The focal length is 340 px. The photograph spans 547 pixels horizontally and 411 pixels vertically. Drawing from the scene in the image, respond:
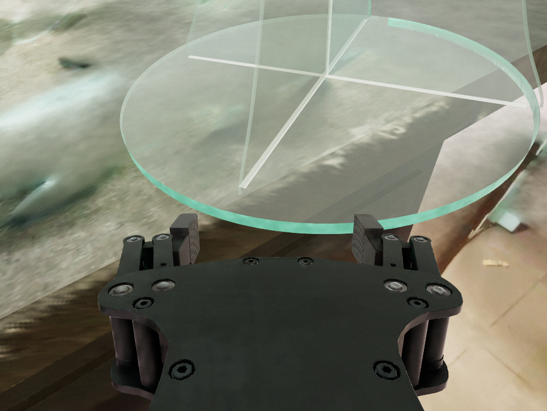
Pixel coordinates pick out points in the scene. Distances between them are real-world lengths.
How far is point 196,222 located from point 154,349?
0.244ft

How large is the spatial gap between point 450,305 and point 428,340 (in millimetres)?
14

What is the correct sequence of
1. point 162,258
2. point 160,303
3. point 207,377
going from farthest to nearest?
point 162,258 > point 160,303 > point 207,377

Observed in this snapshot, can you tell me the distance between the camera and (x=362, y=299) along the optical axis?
0.266 feet

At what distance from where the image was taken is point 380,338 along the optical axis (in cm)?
6.8

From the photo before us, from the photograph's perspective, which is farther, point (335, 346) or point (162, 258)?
point (162, 258)

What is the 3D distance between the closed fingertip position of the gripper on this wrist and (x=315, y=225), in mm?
36

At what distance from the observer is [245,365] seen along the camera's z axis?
2.39 inches

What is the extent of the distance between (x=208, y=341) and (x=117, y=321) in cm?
3.1

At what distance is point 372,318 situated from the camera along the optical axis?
0.242 feet

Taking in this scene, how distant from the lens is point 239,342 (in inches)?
2.60

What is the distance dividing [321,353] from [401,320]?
0.070 ft

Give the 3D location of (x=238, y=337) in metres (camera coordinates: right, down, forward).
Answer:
(-0.007, 0.026, 0.068)

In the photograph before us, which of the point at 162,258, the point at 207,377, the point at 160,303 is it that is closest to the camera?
the point at 207,377

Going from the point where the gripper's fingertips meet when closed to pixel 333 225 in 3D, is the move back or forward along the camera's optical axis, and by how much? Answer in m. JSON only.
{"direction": "forward", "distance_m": 0.028}

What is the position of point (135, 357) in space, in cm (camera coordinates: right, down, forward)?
(-3.6, 4.0, 8.8)

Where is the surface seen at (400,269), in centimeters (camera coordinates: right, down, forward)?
(3.6, 1.8, 9.5)

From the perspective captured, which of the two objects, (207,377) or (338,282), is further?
(338,282)

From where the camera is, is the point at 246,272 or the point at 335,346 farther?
the point at 246,272

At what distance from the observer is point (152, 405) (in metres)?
0.05

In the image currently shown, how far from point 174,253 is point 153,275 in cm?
3.0

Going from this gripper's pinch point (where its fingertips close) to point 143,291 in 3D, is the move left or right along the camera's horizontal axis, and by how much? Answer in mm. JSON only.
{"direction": "left", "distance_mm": 33}

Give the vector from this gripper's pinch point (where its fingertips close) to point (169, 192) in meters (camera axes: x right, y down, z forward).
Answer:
(-0.067, -0.021, 0.060)

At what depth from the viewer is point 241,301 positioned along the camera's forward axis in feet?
0.26

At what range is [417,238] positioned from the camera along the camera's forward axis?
125 millimetres

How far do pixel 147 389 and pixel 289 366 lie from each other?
1.71 inches

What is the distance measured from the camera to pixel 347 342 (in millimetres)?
67
